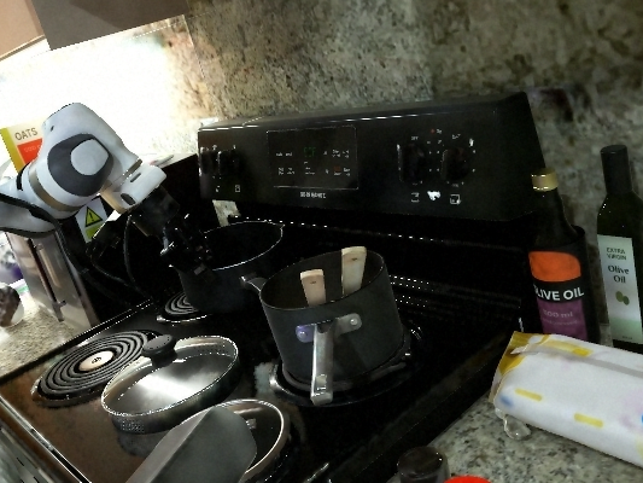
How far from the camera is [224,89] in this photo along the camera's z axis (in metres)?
1.429

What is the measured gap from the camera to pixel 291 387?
37.85 inches

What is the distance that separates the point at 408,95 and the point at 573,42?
11.36 inches

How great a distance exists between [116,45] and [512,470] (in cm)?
141.6

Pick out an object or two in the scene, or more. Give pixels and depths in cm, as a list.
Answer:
- oil bottle (559, 277): 85.2 cm
- clear glass lid (205, 361): 96.7 cm
- dark bottle (631, 248): 80.2 cm
- stove knob (413, 172): 96.2 cm

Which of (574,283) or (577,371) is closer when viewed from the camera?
(577,371)

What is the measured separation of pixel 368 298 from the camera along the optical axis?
0.854 meters

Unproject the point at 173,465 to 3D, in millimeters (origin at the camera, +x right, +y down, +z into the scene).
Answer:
(-60, 91, 276)

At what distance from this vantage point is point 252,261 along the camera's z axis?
3.807 feet

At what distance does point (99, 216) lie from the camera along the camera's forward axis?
1359 mm

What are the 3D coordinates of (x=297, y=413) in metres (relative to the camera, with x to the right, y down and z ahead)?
(-0.031, 0.218, 0.862)

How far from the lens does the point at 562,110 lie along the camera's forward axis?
870 mm

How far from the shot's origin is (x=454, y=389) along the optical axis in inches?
33.16

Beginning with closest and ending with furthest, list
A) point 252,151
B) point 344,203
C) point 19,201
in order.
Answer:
point 19,201
point 344,203
point 252,151

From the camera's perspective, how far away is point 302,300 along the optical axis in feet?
3.299

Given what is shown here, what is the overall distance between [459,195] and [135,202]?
47.8 cm

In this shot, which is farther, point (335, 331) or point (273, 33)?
point (273, 33)

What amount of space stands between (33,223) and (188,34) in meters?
0.615
